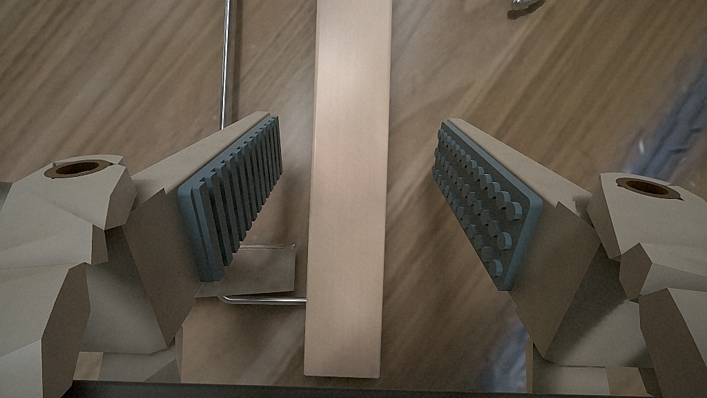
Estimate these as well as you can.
The picture puts the wooden hanger bar seen at (340, 184) at a depth of 110 mm.
The real-world distance between the wooden hanger bar seen at (340, 184) and the point at (404, 12) is approximately 80 mm.
The distance from the camera to the point at (177, 114) is 124 mm.
The camera depth at the point at (355, 263) is 109 mm.
The camera is separated from the point at (356, 42) by 112 mm.
A straight line from the point at (355, 263) to the point at (365, 66) would be 73 mm long.
A straight line from the point at (177, 114) to the point at (356, 42) would be 78 mm long.
